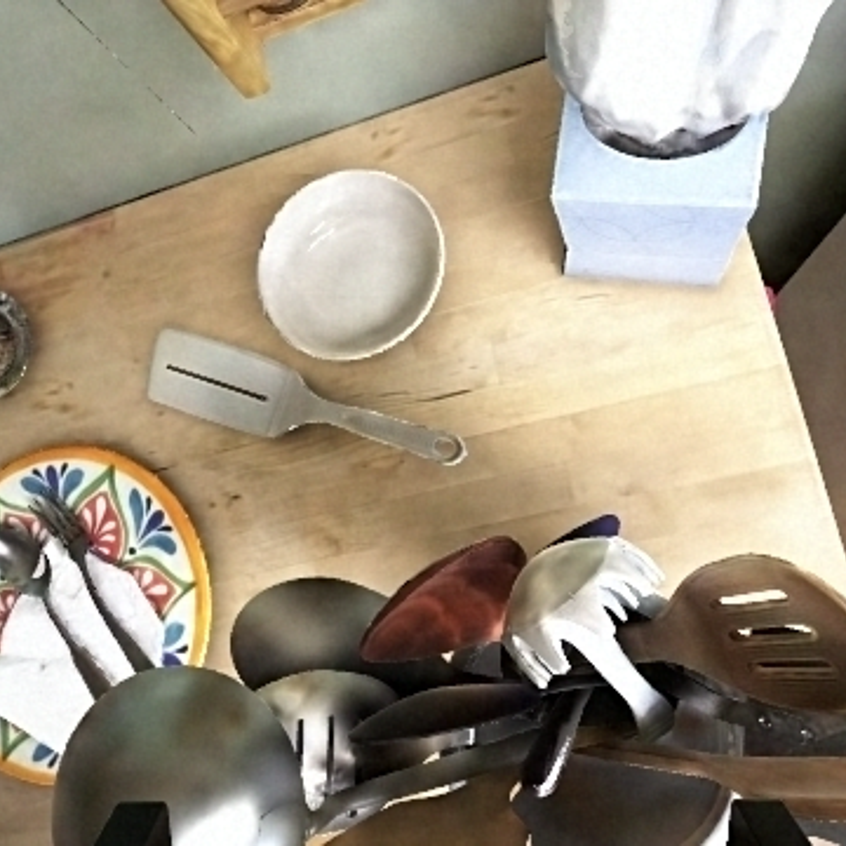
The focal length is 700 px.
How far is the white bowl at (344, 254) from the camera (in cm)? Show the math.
Physical size ≈ 14.2 cm
Edge pixels: (350, 169), (350, 359)
Size in pixels = 359 − 169 = 190 px
Distance from the camera = focal length × physical size / size in pixels = 700 × 14.2 / 190 = 52.3 cm
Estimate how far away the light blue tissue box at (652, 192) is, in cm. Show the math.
Physical size ≈ 10.8 cm
Edge pixels: (552, 183), (756, 202)
Size in pixels = √((756 − 552)² + (202 − 183)²) = 205 px
Distance from the camera = focal length × physical size / size in pixels = 700 × 10.8 / 205 = 36.9 cm
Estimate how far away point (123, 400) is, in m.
0.60
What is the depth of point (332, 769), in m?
0.28
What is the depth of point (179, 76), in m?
0.49
